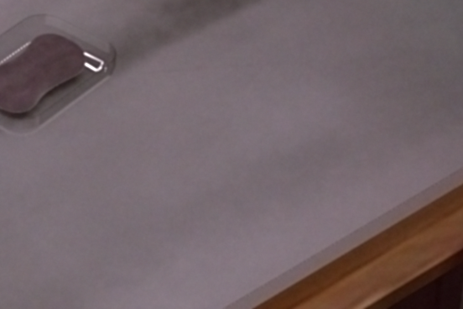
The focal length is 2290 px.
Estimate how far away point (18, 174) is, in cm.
181.2
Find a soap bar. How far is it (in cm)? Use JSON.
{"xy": [15, 84], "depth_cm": 185.4}
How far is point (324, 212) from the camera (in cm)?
177.8
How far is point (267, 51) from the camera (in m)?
1.944
